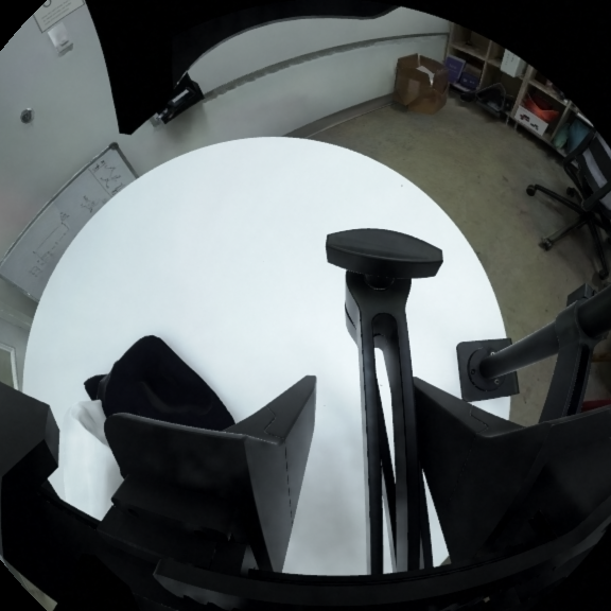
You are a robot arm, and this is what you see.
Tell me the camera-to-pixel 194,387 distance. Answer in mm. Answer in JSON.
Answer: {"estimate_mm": 322}
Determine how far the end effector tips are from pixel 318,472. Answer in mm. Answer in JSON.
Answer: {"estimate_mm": 239}
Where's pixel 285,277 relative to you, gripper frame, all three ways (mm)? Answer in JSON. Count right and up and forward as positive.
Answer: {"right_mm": -73, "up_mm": 4, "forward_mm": 284}
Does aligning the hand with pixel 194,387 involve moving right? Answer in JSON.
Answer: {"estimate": false}
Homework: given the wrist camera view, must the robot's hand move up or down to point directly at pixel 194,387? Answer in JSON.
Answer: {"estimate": "down"}
